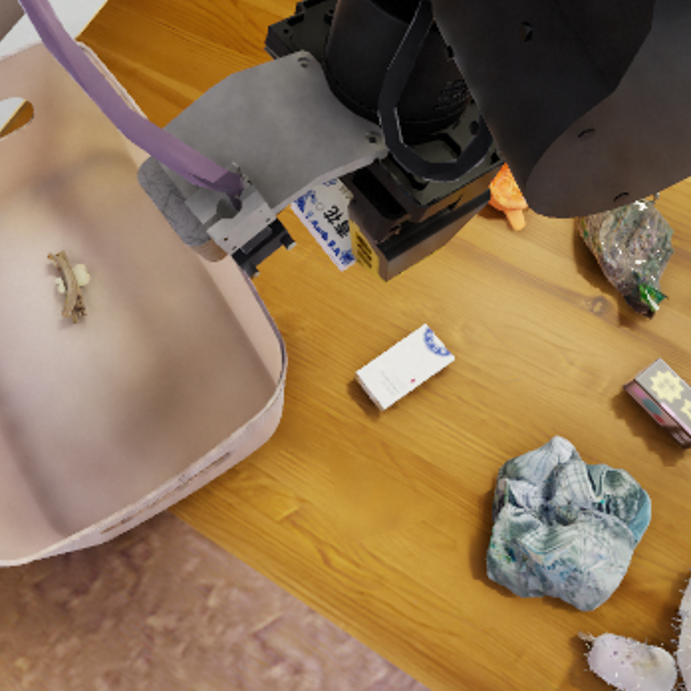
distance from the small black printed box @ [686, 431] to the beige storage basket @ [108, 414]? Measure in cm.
The distance is about 35.1 cm.
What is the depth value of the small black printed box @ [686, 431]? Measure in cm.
41.1 cm.
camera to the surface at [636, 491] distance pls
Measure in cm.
Around 37.8 cm.
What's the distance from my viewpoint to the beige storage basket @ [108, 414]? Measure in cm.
The beige storage basket @ [108, 414] sits about 42.5 cm away.
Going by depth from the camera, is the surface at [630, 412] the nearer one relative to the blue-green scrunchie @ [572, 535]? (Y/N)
N.
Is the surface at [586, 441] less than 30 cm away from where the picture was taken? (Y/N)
N.
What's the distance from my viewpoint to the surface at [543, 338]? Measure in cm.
Roughly 44.9 cm.
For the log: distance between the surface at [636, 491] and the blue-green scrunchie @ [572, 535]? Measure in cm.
Around 4.1 cm, point to point.
